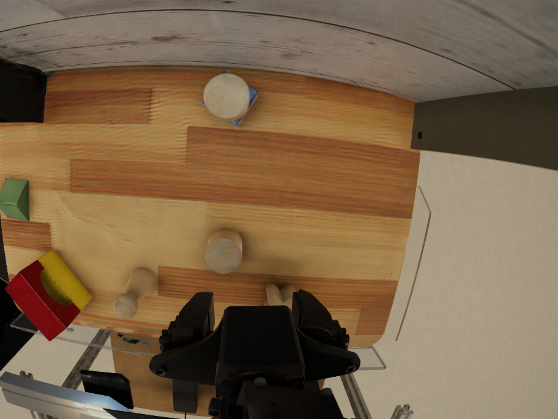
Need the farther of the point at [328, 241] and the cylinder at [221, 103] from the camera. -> the point at [328, 241]
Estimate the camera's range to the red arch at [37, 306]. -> around 20.6 cm
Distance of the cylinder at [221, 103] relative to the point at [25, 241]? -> around 23.8 cm
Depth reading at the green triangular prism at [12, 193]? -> around 22.8 cm
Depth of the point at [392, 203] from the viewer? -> around 28.1 cm
